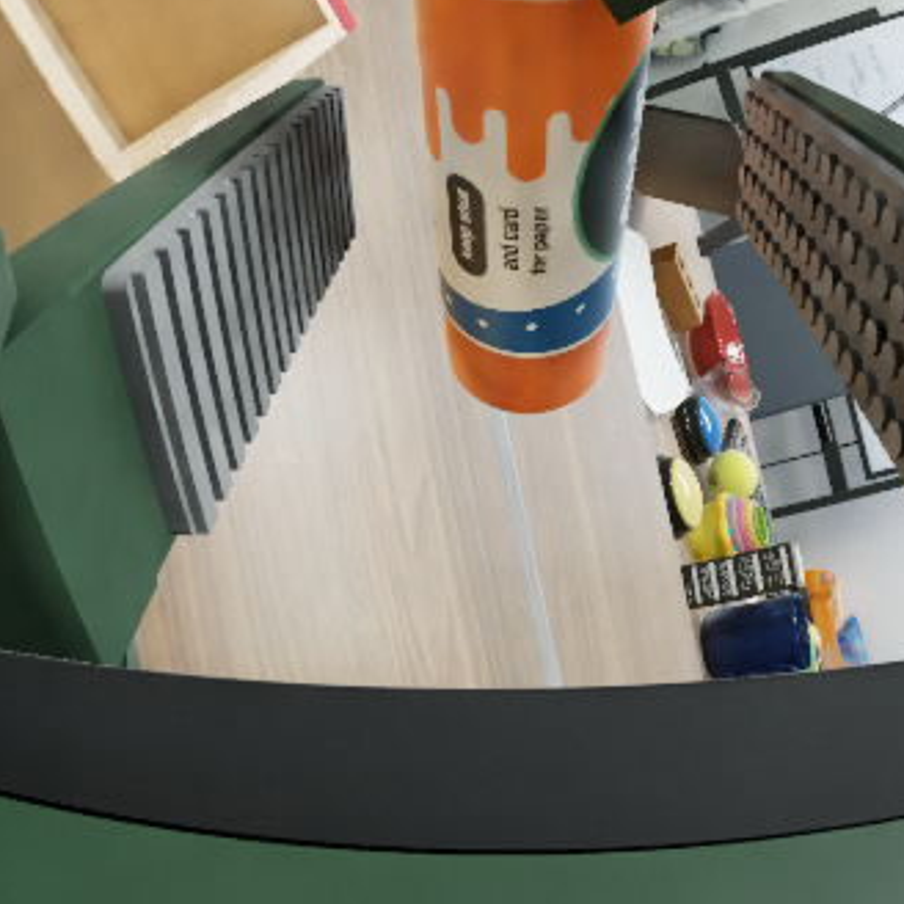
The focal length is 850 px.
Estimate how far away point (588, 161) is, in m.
0.096
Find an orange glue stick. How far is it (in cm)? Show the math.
Position in the image: (527, 205)
Opposite edges: (427, 173), (630, 200)
Span in pixels = √((630 - 427)² + (200 - 173)²) = 205 px
Real span ≈ 2.6 cm
Distance = focal length · real span / span in pixels = 850 · 2.6 / 205 = 10.8 cm
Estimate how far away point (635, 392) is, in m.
0.680
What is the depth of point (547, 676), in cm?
41.1
